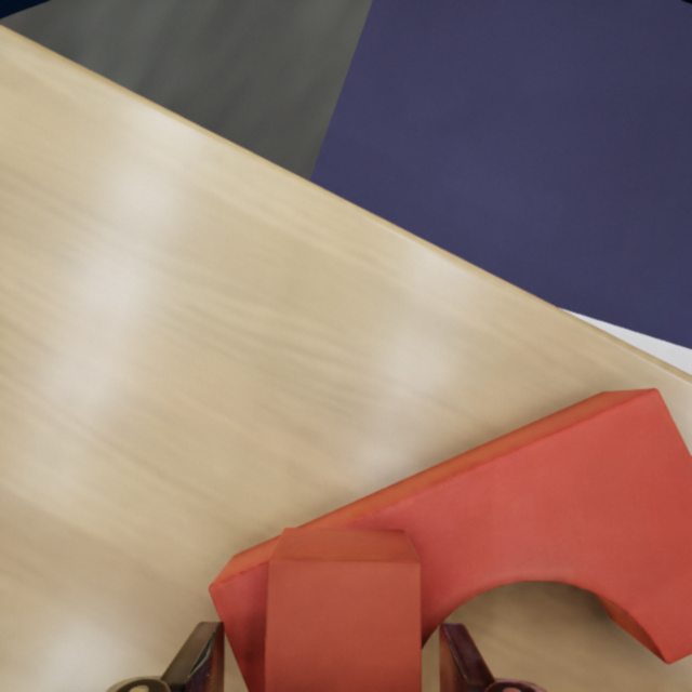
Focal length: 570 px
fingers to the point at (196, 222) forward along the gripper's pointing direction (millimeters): 46
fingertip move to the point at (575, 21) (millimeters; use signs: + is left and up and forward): (-145, 302, 163)
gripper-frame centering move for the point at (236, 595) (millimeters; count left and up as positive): (29, 14)
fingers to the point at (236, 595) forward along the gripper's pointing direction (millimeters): 6
